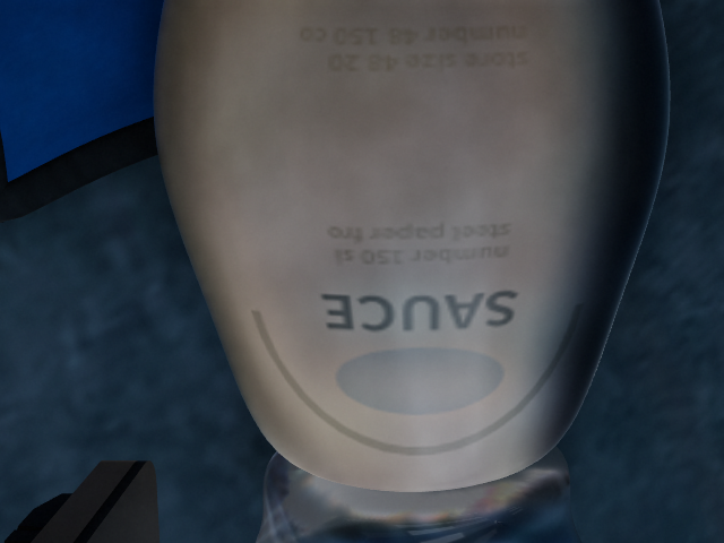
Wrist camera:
> Give the distance from the end effector fingertips to the spot at (370, 165). Round it.
2 inches
> Which direction and how far sideways to align the fingertips with the spot at (579, 101)? Round it.
Right 1 inch
> how much further does the gripper need to advance to be level with the spot at (528, 372)
Round it.
1 inch
> Follow the gripper's pointing line: does it get within 2 inches of the spot at (528, 372)? Reply YES or NO.
YES
> My camera shows the spot at (579, 101); should I move up or down in this frame to point straight at it?
Up
